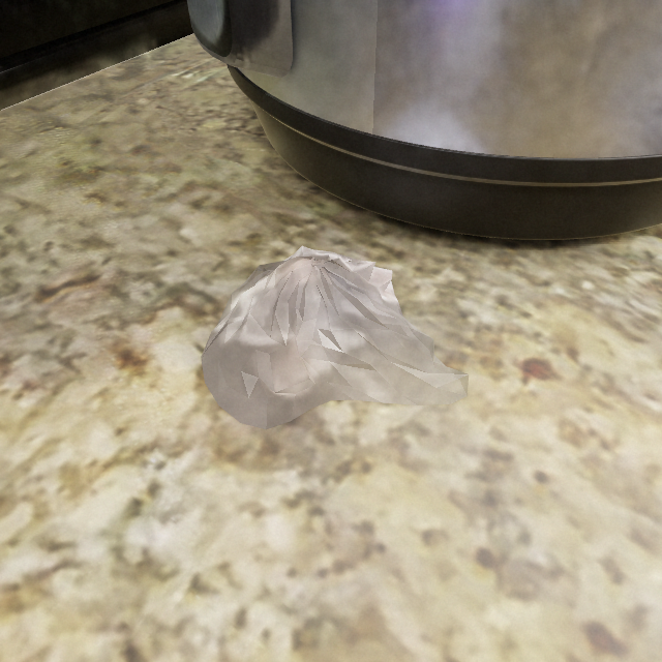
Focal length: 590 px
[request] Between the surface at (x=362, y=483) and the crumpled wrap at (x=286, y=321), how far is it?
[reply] 4.7 cm
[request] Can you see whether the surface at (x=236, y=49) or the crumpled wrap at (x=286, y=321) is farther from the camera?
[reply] the surface at (x=236, y=49)
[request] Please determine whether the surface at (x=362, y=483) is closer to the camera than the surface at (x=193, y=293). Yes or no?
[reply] yes
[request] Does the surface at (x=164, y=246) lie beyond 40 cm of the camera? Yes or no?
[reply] no
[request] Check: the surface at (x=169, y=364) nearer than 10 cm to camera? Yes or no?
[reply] no
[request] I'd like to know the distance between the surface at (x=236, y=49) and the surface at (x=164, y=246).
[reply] 7.2 cm
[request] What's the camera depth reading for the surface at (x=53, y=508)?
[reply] 14.1 cm
